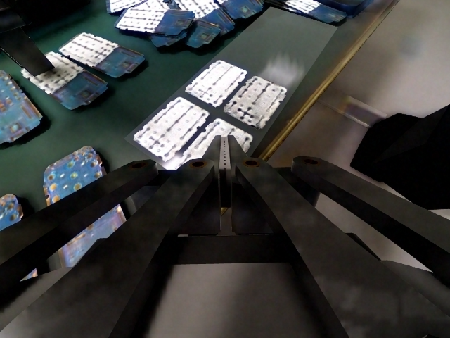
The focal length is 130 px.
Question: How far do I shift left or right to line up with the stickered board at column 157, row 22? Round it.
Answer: 9 centimetres left

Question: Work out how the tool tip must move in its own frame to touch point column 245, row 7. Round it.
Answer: 3 centimetres right, 16 centimetres up, 18 centimetres forward

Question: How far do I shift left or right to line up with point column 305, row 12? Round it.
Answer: 13 centimetres right

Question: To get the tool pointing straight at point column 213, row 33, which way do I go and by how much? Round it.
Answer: 1 centimetre left and 12 centimetres up

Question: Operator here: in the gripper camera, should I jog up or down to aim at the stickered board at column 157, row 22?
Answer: up

